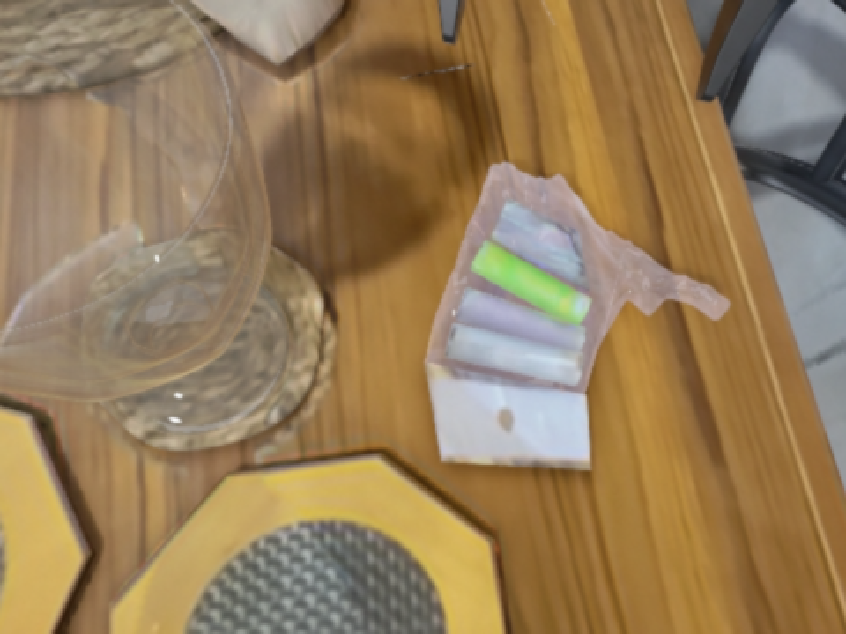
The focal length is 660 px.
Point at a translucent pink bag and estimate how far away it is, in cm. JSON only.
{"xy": [522, 314], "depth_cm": 27.3}
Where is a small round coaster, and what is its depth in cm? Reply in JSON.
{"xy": [305, 317], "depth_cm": 27.5}
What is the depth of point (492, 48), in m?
0.346
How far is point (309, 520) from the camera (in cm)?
25.1
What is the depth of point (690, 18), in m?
0.381
